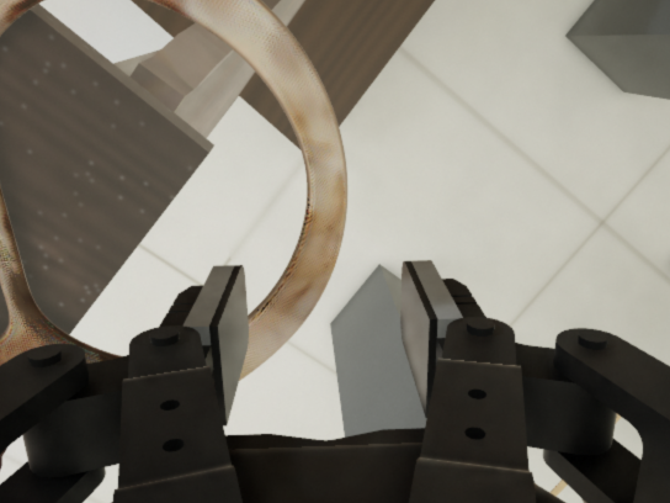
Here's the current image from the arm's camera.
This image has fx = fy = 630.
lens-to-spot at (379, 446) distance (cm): 8.2
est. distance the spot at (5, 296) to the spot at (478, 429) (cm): 17.7
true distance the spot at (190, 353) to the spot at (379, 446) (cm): 3.9
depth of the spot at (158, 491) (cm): 6.3
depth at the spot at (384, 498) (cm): 7.3
